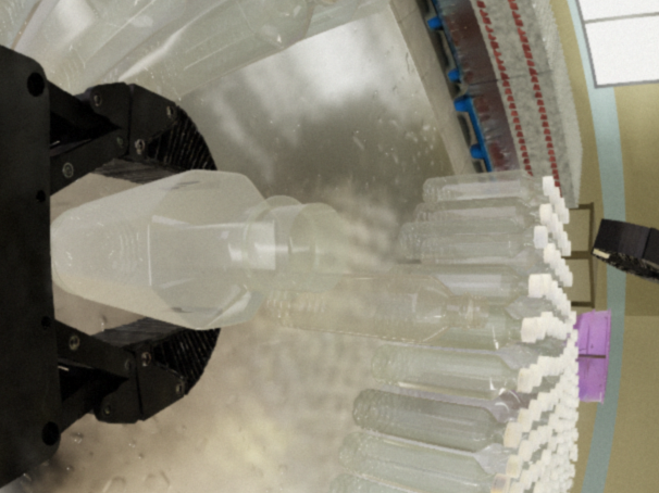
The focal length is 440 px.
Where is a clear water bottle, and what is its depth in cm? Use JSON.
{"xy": [485, 244], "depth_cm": 56.6}
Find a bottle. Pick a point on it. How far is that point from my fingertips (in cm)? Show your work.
Where the fingertips would meet: at (197, 248), depth ≈ 19.3 cm
Bottle: at (195, 280), depth ≈ 12.5 cm
Ahead = object depth - fingertip depth = 12.5 - 19.3 = -6.8 cm
Right of the fingertips ≈ 2.3 cm
Down from the fingertips ≈ 1.0 cm
Distance = √(ahead² + right² + down²) = √((-6.8)² + 2.3² + 1.0²) = 7.2 cm
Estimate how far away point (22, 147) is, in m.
0.064
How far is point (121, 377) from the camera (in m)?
0.117
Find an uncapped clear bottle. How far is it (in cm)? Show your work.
Pixel: (355, 303)
Opposite edges: (375, 337), (377, 273)
Size in pixels = √((377 - 375)² + (337 - 273)²) = 64 px
Actual size ≈ 5.4 cm
Depth = focal length × actual size / size in pixels = 440 × 5.4 / 64 = 37.1 cm
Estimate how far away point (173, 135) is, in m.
0.147
